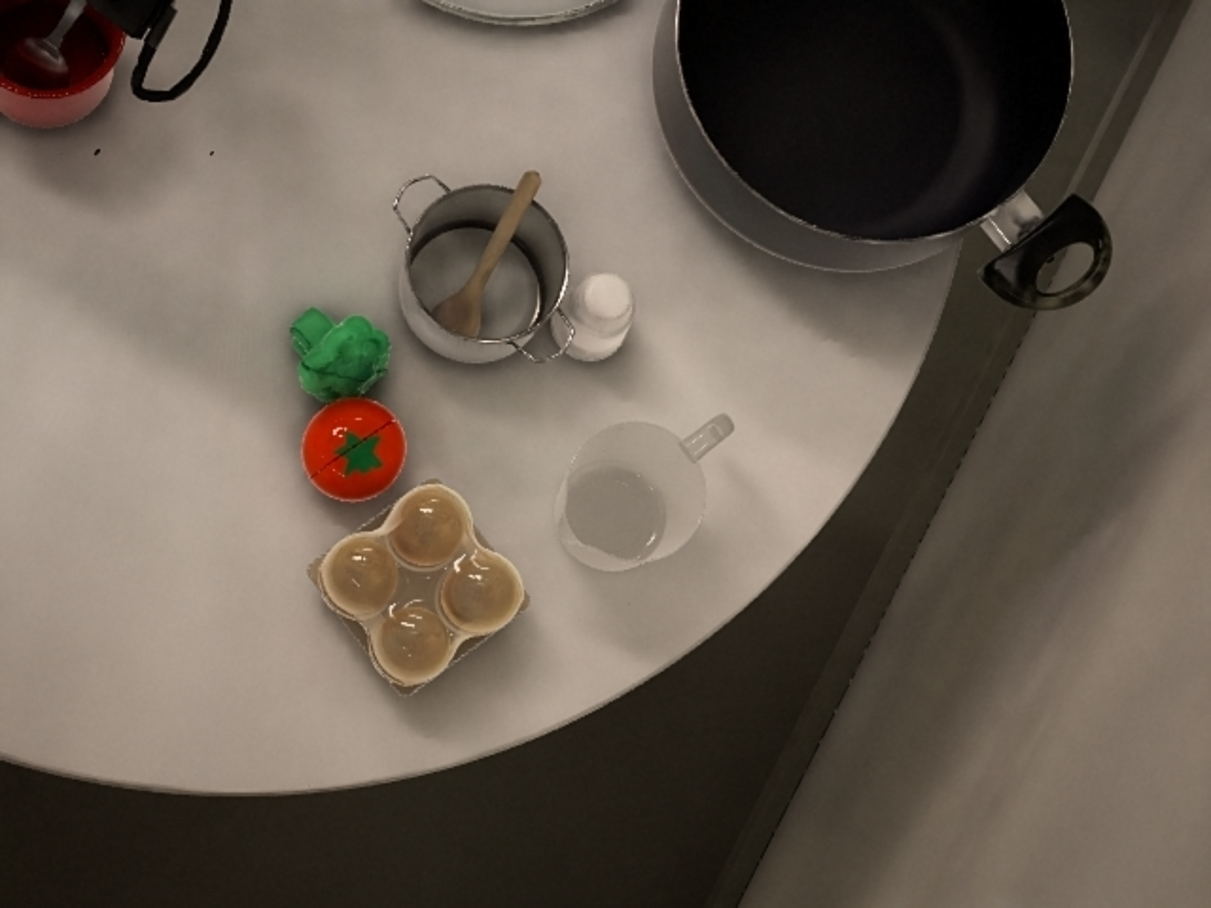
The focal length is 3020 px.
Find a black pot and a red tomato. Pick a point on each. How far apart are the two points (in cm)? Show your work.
Black pot: at (795, 157), depth ≈ 186.5 cm
Red tomato: at (345, 449), depth ≈ 173.7 cm
Gap in the image plane ≈ 32.2 cm
Depth gap = 186.5 - 173.7 = 12.8 cm
Total distance = √(gap in the image plane² + depth gap²) = √(32.2² + 12.8²) = 34.7 cm
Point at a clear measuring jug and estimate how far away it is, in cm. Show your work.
Position in the image: (606, 498)
Edge pixels: (606, 571), (658, 425)
Size in the image = √((658 - 606)² + (571 - 425)²) = 155 px
Physical size ≈ 9.3 cm
Distance from the camera = focal length · physical size / size in the image = 3020 · 9.3 / 155 = 181.2 cm
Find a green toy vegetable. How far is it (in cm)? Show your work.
Position in the image: (349, 350)
Edge pixels: (303, 358), (388, 340)
Size in the image = √((388 - 303)² + (358 - 340)²) = 87 px
Physical size ≈ 5.2 cm
Distance from the camera = focal length · physical size / size in the image = 3020 · 5.2 / 87 = 180.5 cm
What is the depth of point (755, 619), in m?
2.59
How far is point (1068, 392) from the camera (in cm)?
227.5
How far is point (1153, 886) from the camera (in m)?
1.47
